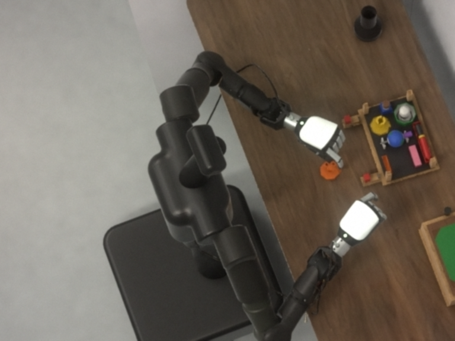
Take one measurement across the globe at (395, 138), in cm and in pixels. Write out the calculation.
Actual span ~ 4.8 cm
Endpoints: (395, 130), (395, 147)
Span in the image = 147 - 130 = 17 px
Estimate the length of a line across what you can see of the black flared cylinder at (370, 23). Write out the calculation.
Actual span ~ 7.8 cm
Endpoints: (354, 23), (381, 23)
Span in the image = 381 - 354 = 27 px
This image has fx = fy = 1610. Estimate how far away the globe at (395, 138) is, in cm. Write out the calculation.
Depth = focal length * actual span / span in the image = 1610 * 4.8 / 17 = 454.6 cm
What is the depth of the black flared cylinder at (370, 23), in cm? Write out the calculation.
Depth = focal length * actual span / span in the image = 1610 * 7.8 / 27 = 465.1 cm
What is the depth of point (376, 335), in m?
4.45
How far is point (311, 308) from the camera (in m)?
4.48
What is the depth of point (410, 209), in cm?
453.7
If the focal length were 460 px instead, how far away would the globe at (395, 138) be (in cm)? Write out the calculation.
Depth = focal length * actual span / span in the image = 460 * 4.8 / 17 = 129.9 cm
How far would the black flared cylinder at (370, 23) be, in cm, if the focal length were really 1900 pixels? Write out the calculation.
Depth = focal length * actual span / span in the image = 1900 * 7.8 / 27 = 548.9 cm
